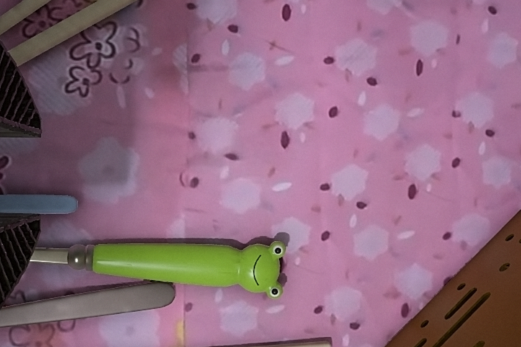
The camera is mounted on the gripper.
Right now, the fork is 3.4 inches from the gripper tips.
The straight-line distance between the gripper tips and the chopstick at x=108, y=9 is 3.5 inches.
Centering the tool tip on the metal spoon at x=92, y=304 calls for a sideways translation of 0.4 inches to the right.
